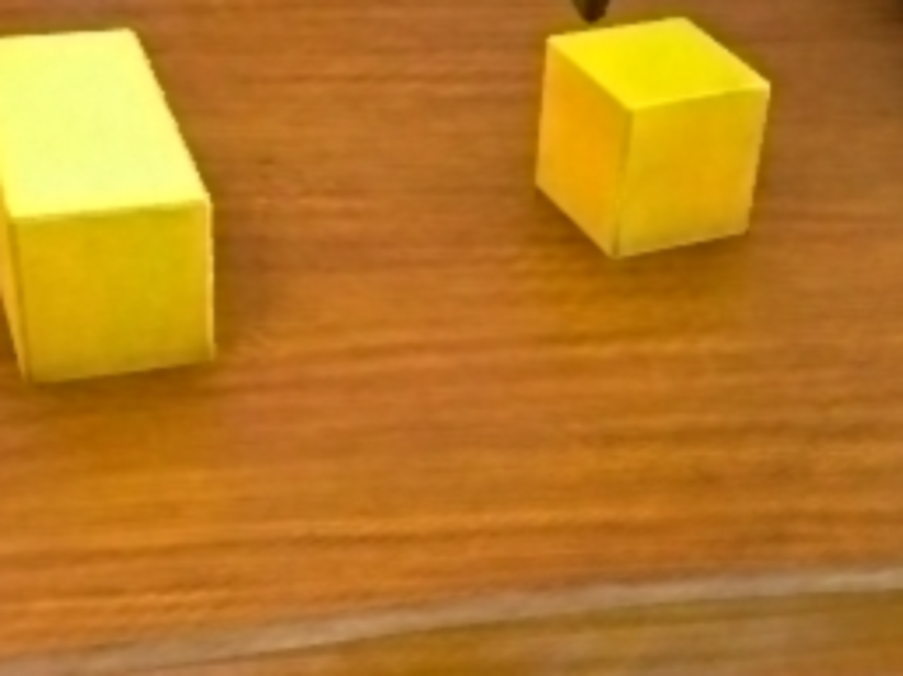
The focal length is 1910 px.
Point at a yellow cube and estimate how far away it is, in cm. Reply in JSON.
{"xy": [642, 131], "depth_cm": 31.9}
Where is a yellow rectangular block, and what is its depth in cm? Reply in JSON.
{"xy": [57, 208], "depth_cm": 27.4}
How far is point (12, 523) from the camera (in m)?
0.263
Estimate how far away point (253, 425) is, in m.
0.285
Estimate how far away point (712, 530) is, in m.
0.275
